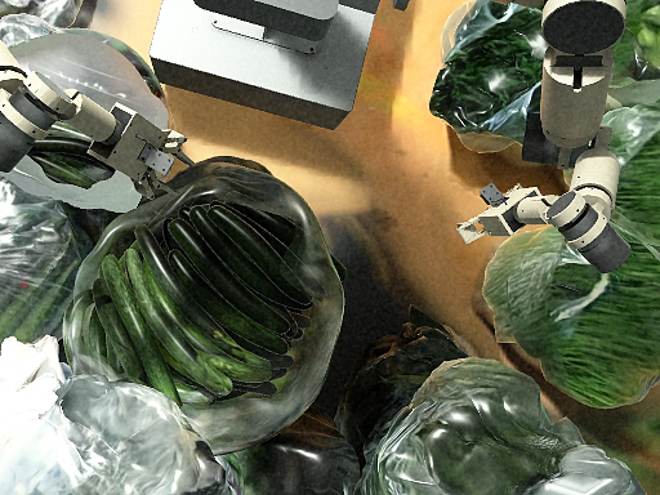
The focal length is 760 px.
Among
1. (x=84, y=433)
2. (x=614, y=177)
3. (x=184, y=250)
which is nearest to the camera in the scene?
(x=614, y=177)

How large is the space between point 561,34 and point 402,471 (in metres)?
0.789

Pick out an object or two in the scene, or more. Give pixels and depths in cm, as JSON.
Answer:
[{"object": "dark green cucumber", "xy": [223, 217], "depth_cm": 135.8}]

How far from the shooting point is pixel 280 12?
0.809 meters

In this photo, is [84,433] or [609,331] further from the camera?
[609,331]

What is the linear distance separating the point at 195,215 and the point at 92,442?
1.393ft

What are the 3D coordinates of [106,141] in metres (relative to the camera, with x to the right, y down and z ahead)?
(-0.301, -0.143, 1.029)

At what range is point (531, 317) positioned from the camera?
1.881 metres

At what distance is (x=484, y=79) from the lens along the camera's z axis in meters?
1.943

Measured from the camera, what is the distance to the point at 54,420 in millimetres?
1290

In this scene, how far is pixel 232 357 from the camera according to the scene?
1362 millimetres

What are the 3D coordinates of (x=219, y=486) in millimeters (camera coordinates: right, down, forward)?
(-182, 396, 1266)

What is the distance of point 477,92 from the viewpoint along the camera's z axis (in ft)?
6.291

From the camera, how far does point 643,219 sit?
6.471 ft

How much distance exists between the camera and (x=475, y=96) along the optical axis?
6.292ft

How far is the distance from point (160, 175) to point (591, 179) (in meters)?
1.075

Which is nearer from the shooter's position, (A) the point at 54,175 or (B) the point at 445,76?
(A) the point at 54,175

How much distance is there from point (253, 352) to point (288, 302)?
4.86 inches
